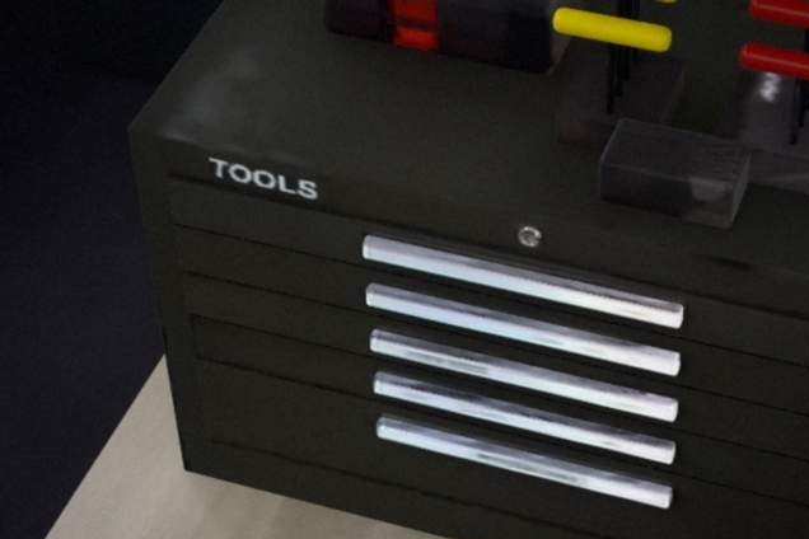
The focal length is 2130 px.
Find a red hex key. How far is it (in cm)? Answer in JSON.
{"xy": [800, 70], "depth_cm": 159.2}
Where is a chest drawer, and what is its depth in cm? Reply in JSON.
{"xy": [590, 380], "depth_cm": 174.1}
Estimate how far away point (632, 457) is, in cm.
178.8
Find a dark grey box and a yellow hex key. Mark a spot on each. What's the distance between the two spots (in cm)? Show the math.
Dark grey box: pixel (721, 172), depth ≈ 161.4 cm
Yellow hex key: pixel (570, 22), depth ≈ 163.7 cm
Difference in the image plane ≈ 16.3 cm
Depth difference = 163.7 - 161.4 = 2.3 cm
Total distance = √(difference in the image plane² + depth difference²) = √(16.3² + 2.3²) = 16.5 cm
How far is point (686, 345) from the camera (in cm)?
168.1
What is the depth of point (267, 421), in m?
1.920
